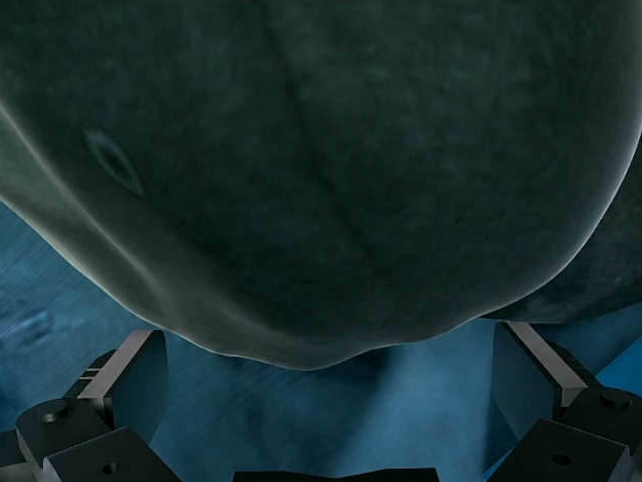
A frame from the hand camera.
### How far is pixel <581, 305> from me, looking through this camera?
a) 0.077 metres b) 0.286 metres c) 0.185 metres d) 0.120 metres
c)

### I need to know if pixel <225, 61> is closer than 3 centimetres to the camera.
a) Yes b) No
b)

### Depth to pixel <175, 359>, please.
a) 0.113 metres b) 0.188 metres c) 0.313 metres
b)

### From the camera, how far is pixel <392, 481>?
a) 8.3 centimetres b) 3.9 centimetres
a)

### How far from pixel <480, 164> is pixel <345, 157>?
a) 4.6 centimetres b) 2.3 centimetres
b)

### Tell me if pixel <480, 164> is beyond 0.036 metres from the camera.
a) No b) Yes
b)

